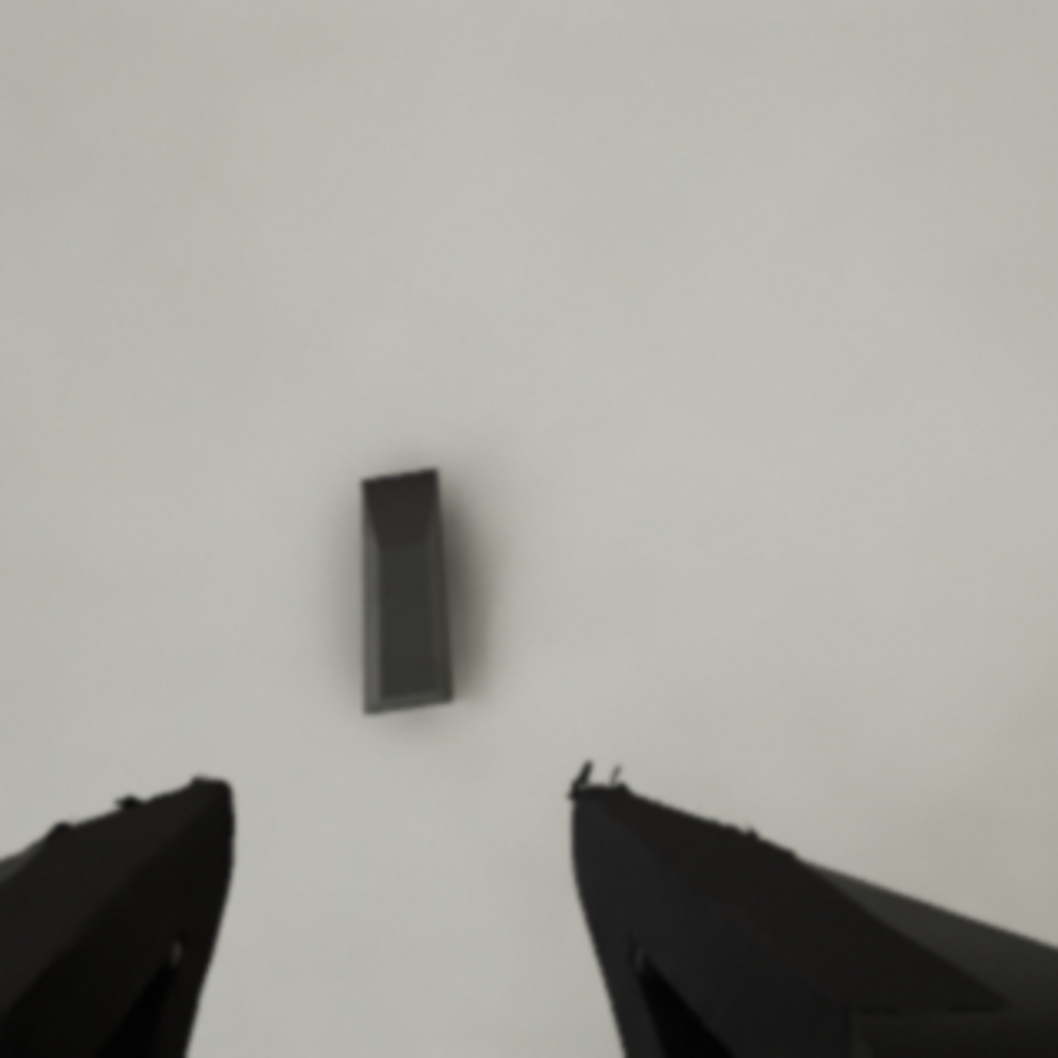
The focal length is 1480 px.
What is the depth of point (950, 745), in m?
0.257
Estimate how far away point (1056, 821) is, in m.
0.260
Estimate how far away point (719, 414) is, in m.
0.244
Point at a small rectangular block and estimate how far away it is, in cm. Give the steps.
Location: (411, 639)
Edges: (404, 473), (408, 710)
Size in the image = sqrt((408 - 404)^2 + (710 - 473)^2) = 237 px
Physical size ≈ 4.0 cm
Depth = focal length * physical size / size in the image = 1480 * 4.0 / 237 = 25.0 cm
